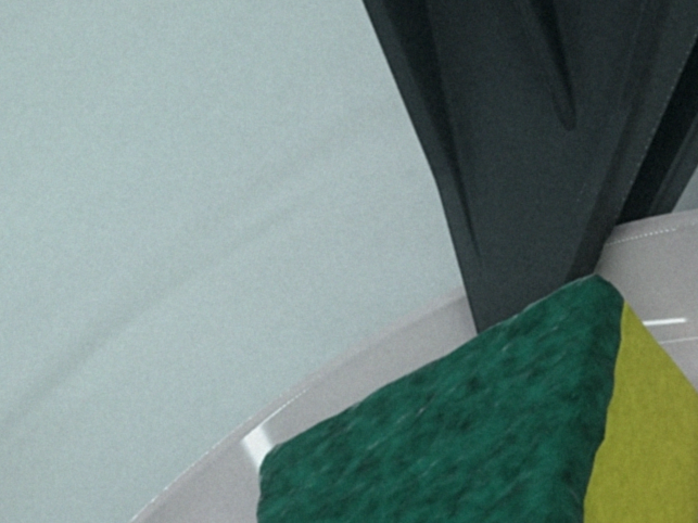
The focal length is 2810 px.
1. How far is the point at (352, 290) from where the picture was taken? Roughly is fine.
Around 50 cm.
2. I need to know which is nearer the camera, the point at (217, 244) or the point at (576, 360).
It looks like the point at (576, 360) is nearer.
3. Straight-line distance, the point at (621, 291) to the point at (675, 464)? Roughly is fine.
It comes to 5 cm.
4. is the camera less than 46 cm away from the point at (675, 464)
yes
